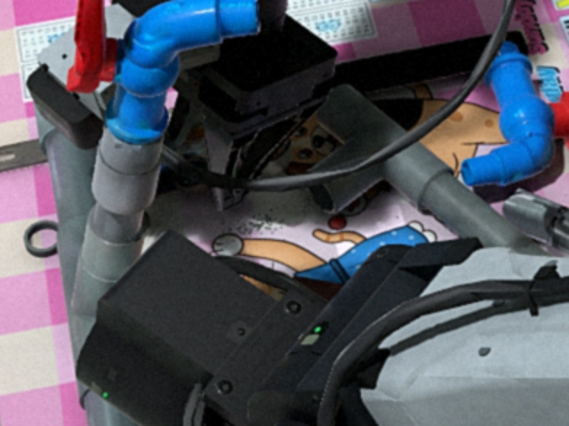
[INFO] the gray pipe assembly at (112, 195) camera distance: 769 mm
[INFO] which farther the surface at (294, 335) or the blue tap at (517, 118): the blue tap at (517, 118)
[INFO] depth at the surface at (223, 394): 573 mm
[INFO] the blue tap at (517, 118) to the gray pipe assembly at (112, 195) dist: 251 mm
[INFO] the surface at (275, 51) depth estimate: 855 mm
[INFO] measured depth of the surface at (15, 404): 859 mm
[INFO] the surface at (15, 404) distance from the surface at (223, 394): 308 mm
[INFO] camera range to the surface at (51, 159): 913 mm
